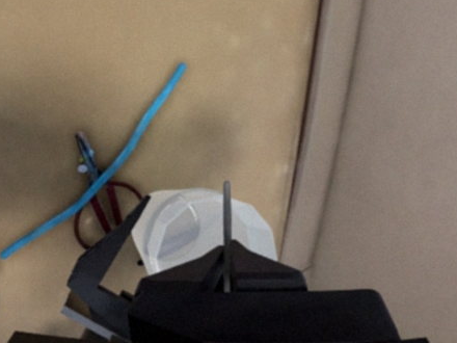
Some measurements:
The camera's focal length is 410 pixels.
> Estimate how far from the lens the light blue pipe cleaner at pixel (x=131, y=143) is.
13.7 inches
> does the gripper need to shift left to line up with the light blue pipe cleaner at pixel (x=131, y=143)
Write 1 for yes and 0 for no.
1
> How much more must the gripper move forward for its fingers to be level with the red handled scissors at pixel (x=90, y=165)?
6.1 inches
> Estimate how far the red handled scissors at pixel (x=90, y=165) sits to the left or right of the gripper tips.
left by 4.8 inches
